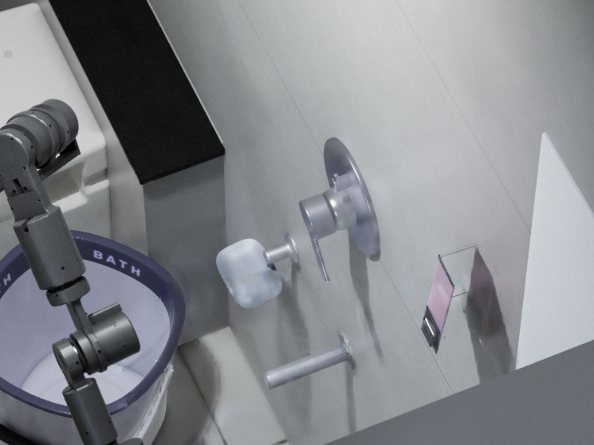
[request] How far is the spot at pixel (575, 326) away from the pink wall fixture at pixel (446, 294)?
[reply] about 0.31 m
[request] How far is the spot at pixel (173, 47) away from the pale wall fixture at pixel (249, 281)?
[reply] about 0.49 m
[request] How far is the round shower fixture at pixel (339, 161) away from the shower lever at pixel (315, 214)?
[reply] about 0.08 m
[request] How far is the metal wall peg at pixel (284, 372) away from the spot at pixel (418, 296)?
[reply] about 0.51 m
